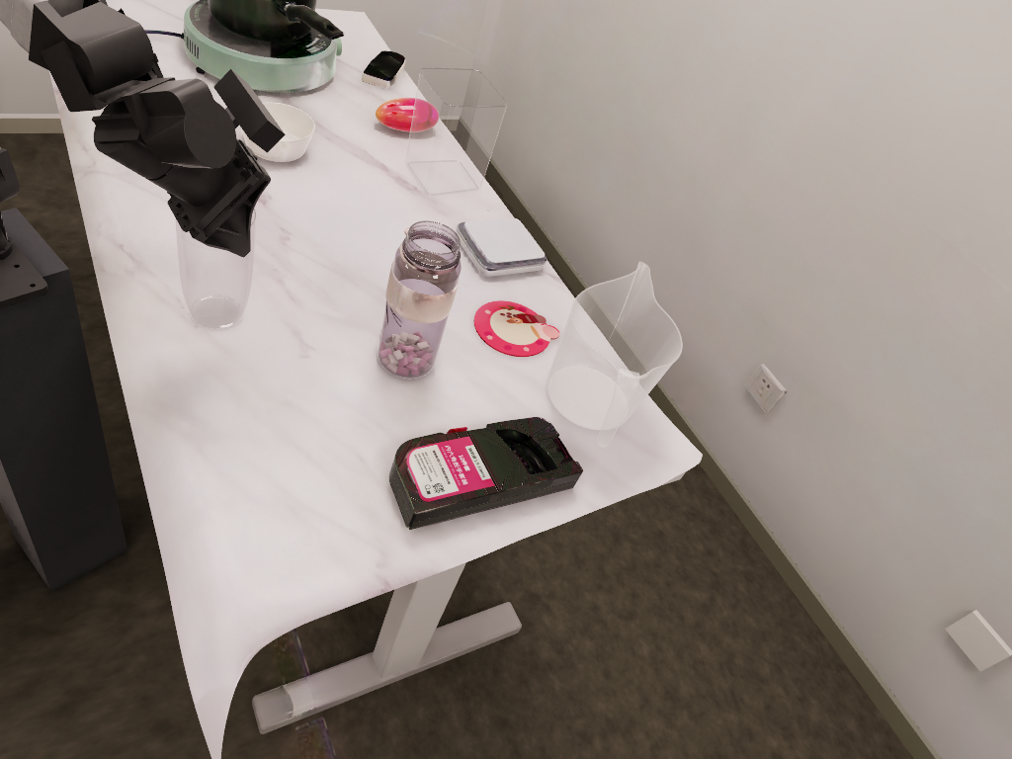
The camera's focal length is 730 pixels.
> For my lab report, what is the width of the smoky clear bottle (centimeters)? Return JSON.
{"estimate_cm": 7.9}
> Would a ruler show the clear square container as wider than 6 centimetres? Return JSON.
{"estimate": true}
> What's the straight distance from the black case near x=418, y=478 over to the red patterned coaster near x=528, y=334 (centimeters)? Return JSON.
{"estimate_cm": 33.8}
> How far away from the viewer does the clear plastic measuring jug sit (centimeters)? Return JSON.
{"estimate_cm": 90.6}
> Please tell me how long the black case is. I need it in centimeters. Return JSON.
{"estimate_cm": 21.6}
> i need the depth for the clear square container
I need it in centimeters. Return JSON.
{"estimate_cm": 112.5}
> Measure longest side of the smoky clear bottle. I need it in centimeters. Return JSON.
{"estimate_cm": 20.5}
